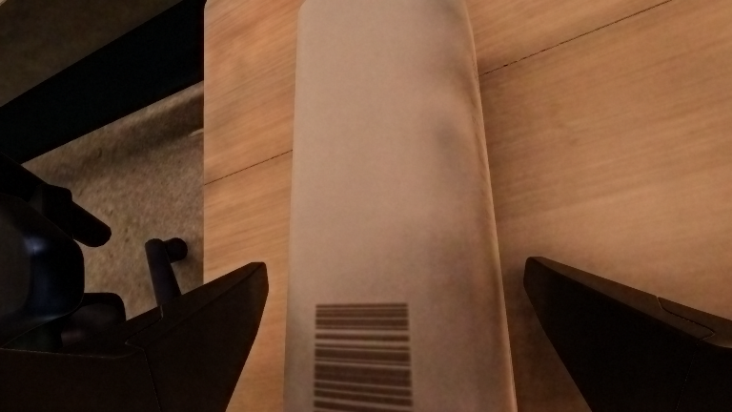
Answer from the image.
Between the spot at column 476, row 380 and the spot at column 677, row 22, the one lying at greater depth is the spot at column 677, row 22.
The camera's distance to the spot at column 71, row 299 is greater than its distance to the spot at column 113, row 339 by 166mm.
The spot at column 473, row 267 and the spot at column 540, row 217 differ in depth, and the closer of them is the spot at column 473, row 267.
